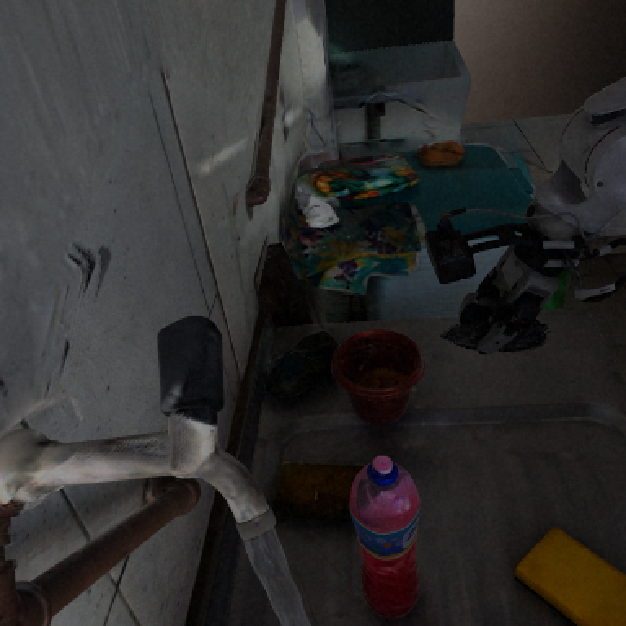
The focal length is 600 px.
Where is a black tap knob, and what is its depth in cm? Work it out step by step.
Location: (199, 379)
Opposite edges: (188, 316), (192, 405)
Apparent size = √((192 - 188)² + (405 - 316)²) = 89 px
Actual size ≈ 3.8 cm
Depth = focal length · actual size / apparent size = 600 · 3.8 / 89 = 25.6 cm
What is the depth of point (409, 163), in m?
1.586
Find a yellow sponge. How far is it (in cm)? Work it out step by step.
Location: (600, 592)
Opposite edges: (562, 616), (602, 559)
Apparent size = √((602 - 562)² + (616 - 559)²) = 70 px
Actual size ≈ 7.6 cm
Depth = focal length · actual size / apparent size = 600 · 7.6 / 70 = 65.1 cm
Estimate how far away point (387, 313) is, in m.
1.382
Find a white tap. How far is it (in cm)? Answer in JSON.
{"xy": [180, 452], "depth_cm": 23.4}
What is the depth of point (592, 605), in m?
0.608
